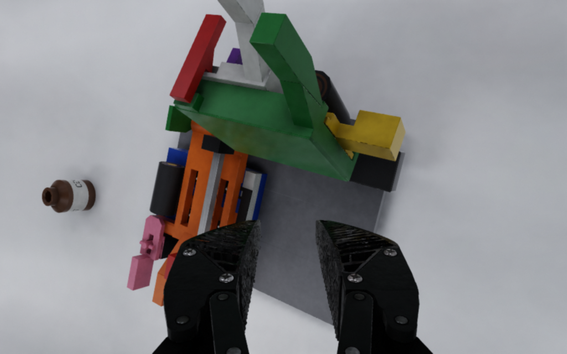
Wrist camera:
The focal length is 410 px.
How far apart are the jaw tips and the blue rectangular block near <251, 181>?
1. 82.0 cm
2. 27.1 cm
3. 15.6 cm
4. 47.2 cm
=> 3
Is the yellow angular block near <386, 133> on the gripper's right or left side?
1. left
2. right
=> 2
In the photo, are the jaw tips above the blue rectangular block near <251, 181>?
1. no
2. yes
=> 1
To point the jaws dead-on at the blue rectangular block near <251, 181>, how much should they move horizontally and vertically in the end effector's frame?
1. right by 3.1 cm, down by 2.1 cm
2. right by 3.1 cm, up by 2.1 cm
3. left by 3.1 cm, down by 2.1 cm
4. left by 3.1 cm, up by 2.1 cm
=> 3
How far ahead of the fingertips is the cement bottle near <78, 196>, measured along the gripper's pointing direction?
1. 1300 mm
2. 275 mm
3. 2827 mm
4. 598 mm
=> 2
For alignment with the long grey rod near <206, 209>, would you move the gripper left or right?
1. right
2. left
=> 2
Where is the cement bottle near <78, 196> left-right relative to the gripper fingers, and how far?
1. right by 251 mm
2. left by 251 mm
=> 2
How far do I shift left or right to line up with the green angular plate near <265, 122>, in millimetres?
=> Left by 12 mm
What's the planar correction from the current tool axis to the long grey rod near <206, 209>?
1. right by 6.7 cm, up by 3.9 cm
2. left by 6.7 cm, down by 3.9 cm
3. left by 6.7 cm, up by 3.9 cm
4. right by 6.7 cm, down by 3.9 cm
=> 2
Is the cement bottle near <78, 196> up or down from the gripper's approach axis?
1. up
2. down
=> 2
